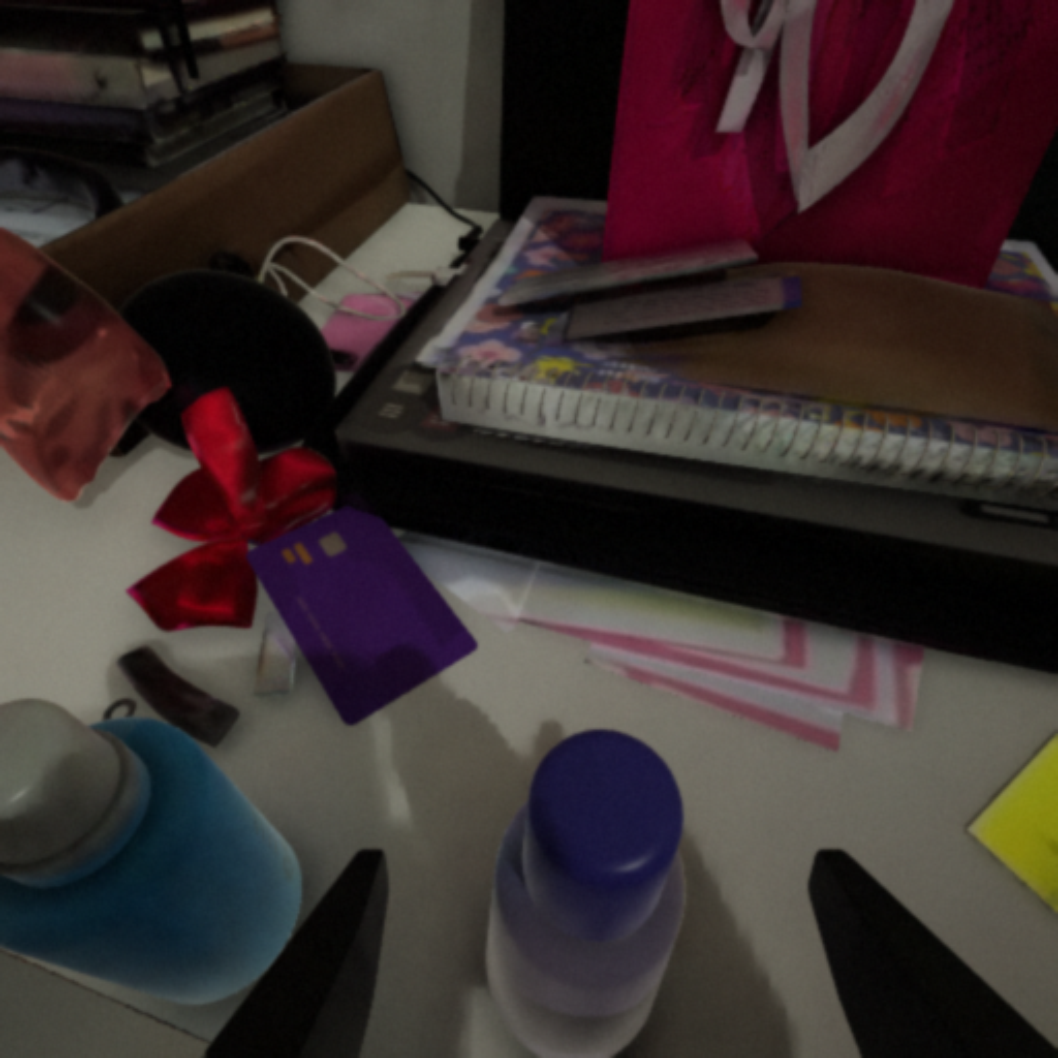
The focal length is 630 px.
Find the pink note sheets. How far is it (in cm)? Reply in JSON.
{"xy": [732, 676], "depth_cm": 22.1}
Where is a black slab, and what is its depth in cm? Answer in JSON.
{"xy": [705, 567], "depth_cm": 24.2}
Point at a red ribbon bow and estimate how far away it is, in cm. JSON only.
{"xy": [222, 519], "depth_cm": 26.3}
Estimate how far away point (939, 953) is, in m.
0.084
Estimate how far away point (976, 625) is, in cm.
23.0
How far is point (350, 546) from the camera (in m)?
0.255
